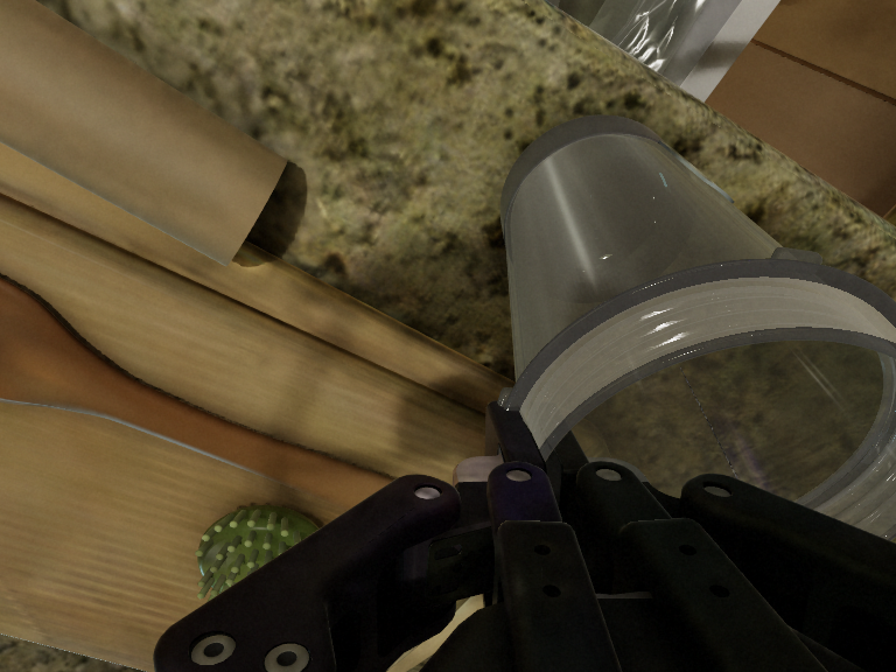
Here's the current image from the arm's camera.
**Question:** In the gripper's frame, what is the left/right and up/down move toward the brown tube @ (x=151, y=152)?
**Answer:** left 0.115 m / up 0.071 m

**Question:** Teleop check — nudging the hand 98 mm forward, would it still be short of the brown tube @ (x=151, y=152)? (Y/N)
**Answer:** N

